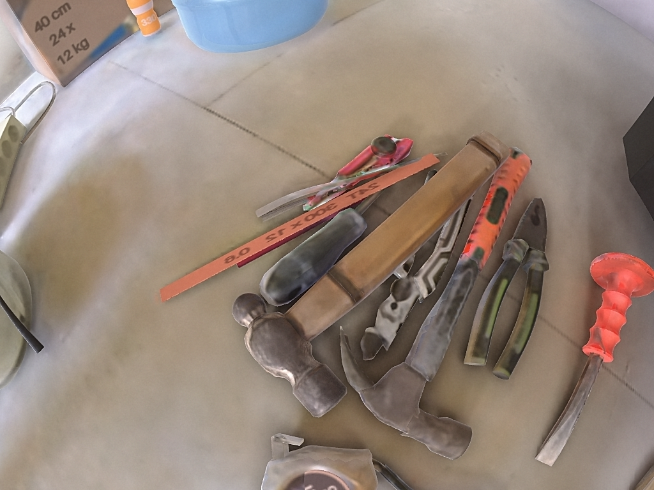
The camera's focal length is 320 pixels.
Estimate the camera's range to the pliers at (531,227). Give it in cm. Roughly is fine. 28 cm.
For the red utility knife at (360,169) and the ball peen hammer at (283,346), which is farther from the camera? The red utility knife.
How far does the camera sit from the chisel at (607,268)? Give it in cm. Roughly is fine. 23 cm.
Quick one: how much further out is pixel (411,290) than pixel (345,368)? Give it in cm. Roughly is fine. 4 cm.
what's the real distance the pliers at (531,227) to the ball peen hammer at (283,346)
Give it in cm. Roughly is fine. 26 cm.
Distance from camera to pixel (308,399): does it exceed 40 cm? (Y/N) N.
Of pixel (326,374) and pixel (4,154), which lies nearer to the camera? Pixel (326,374).
